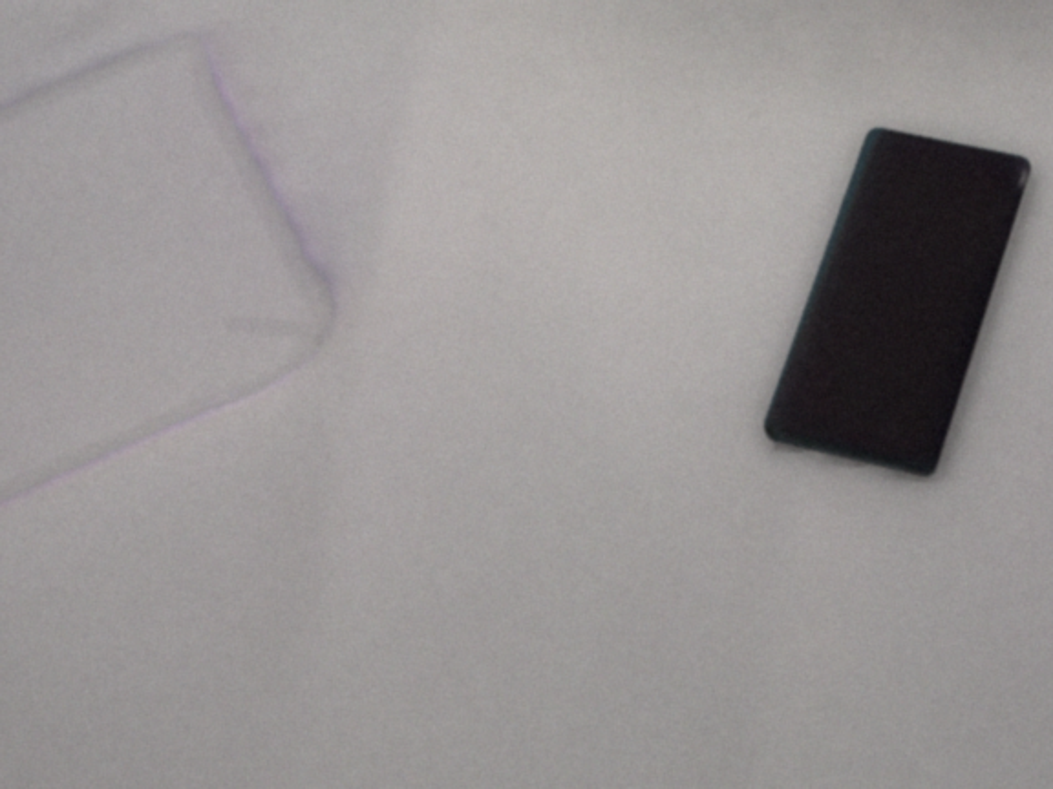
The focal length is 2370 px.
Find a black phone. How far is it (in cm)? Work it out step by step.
Pixel: (907, 368)
Edges: (817, 273), (983, 325)
Apparent size = √((983 − 817)² + (325 − 273)²) = 174 px
Real size ≈ 7.2 cm
Depth = focal length × real size / apparent size = 2370 × 7.2 / 174 = 98.1 cm
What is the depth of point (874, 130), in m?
1.009
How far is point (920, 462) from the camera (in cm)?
93.0
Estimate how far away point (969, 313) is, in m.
0.960
